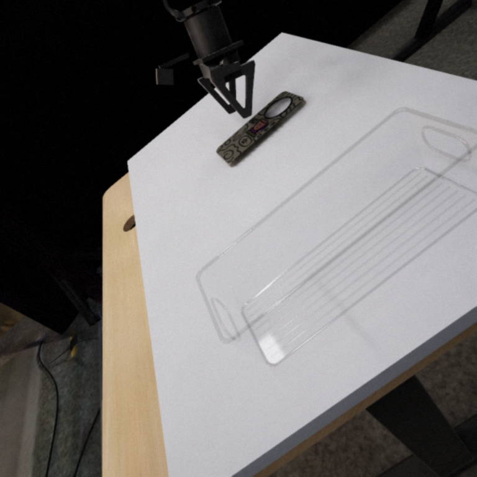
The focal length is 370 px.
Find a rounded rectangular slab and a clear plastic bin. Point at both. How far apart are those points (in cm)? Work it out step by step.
Rounded rectangular slab: at (236, 142), depth ≈ 63.4 cm
Clear plastic bin: at (339, 246), depth ≈ 37.9 cm
Offset across the image ≈ 20.5 cm
Depth offset = 63.4 − 37.9 = 25.5 cm
Straight-line distance = √(offset across the image² + depth offset²) = √(20.5² + 25.5²) = 32.7 cm
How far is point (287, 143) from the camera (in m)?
0.56
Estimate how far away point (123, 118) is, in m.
1.62
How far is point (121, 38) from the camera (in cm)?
148.4
